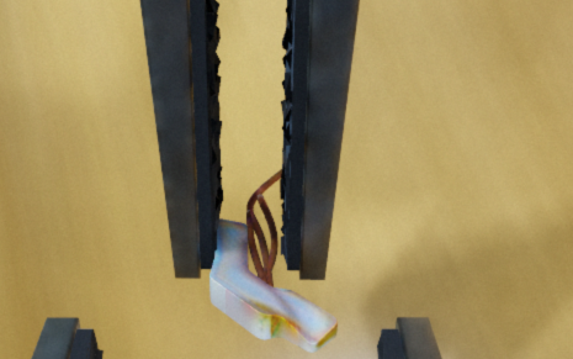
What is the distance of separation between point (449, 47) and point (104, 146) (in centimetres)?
10.0

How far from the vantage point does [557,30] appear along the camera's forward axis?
221 mm

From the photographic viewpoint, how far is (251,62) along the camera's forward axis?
0.25 metres

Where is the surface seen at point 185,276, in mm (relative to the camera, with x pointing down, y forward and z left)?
(16, 140, 16)

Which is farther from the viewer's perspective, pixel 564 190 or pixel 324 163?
pixel 564 190

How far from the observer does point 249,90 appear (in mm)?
244

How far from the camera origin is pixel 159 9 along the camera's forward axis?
116mm

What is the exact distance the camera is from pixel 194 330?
222 millimetres

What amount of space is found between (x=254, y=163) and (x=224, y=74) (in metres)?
0.03

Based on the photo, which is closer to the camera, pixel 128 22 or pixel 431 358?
pixel 431 358

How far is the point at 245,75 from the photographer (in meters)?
0.25

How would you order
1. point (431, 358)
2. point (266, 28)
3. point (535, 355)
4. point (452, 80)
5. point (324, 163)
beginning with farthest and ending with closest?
point (266, 28) > point (452, 80) > point (535, 355) > point (324, 163) > point (431, 358)

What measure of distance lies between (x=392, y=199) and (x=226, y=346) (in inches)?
2.17

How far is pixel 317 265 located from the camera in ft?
0.46

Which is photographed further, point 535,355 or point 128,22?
point 128,22

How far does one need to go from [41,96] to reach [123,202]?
1.95 inches

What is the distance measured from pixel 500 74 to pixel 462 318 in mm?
62

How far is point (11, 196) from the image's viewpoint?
10.11 inches

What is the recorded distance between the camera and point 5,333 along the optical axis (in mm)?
240

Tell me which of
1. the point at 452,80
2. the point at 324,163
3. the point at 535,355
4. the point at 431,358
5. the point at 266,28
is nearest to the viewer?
the point at 431,358

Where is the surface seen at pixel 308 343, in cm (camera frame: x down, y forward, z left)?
(2.3, 12.6, -0.3)

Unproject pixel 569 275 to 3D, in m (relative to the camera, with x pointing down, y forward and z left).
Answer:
(0.021, 0.198, -0.063)

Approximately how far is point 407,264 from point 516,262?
0.03 metres
